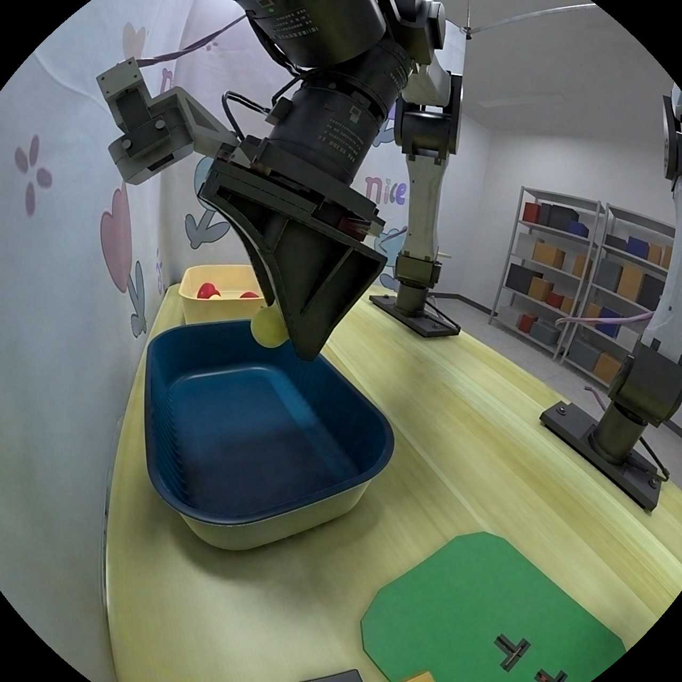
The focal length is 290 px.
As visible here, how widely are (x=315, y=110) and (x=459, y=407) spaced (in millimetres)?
334

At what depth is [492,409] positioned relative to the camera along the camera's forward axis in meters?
0.334

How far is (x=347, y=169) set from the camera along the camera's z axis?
137 mm

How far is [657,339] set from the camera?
0.166 metres

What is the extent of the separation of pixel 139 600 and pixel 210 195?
21.8 centimetres

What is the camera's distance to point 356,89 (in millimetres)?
115

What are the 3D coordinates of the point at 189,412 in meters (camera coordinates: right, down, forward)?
(-0.146, 0.069, 0.250)

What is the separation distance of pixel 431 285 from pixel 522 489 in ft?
1.369

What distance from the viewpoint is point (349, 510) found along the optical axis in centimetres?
18.5

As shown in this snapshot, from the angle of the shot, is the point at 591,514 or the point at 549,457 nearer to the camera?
the point at 591,514

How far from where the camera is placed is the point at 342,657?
89mm

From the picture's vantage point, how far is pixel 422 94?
0.799 ft

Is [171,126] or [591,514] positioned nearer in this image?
[171,126]

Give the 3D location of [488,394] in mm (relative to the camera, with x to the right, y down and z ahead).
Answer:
(207, 75, 370)

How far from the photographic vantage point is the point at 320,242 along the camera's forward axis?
0.484ft

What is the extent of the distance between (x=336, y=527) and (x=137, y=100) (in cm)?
27.2

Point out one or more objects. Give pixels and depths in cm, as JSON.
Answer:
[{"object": "dark blue storage box", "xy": [302, 430], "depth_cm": 25.9}]

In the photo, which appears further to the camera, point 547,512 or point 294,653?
point 547,512
